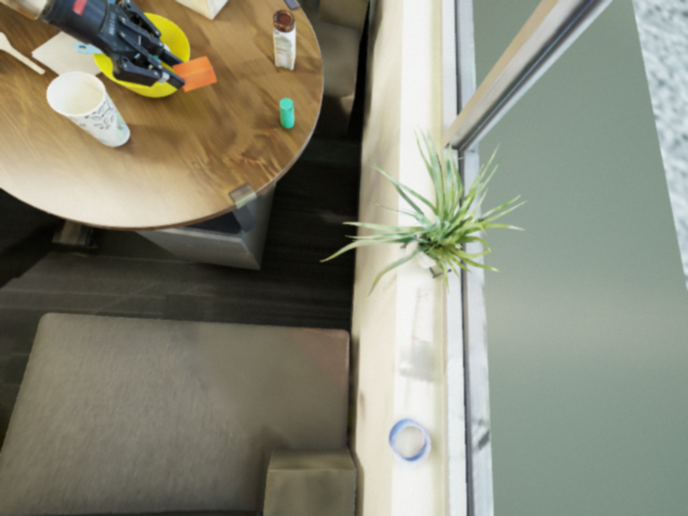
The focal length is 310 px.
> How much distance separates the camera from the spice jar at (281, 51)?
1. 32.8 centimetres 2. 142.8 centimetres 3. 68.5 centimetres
3
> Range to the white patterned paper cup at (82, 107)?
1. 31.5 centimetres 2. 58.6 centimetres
2
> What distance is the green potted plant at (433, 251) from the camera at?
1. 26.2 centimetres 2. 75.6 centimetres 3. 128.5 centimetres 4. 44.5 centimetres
2
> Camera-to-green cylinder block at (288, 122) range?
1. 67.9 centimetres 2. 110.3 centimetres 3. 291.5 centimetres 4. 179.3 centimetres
1
